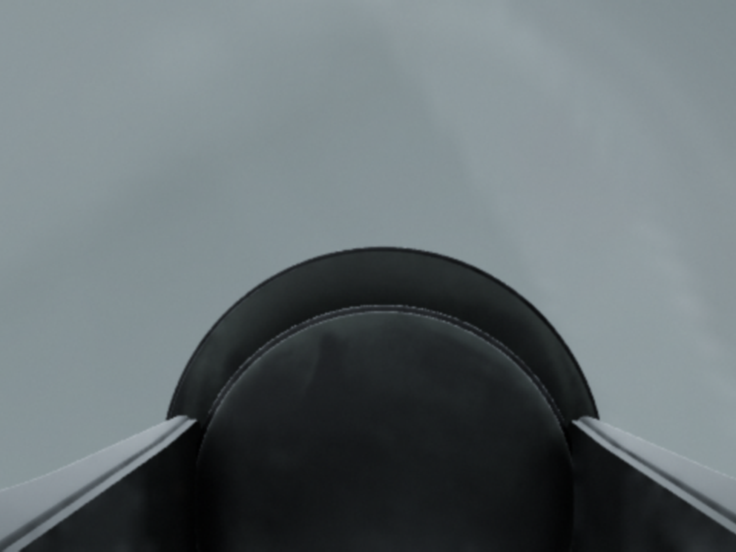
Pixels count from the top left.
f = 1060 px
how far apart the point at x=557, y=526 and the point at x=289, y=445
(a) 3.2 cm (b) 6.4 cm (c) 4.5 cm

(a) 3.2 cm

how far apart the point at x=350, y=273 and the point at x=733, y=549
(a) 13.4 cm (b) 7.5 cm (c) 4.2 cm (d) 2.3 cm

(b) 7.5 cm

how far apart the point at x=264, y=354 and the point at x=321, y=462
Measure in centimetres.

1.4 cm

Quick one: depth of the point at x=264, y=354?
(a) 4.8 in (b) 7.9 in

(a) 4.8 in

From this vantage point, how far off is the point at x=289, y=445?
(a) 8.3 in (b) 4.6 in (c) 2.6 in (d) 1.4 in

(b) 4.6 in

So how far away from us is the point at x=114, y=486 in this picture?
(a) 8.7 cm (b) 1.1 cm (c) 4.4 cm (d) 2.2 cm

(a) 8.7 cm

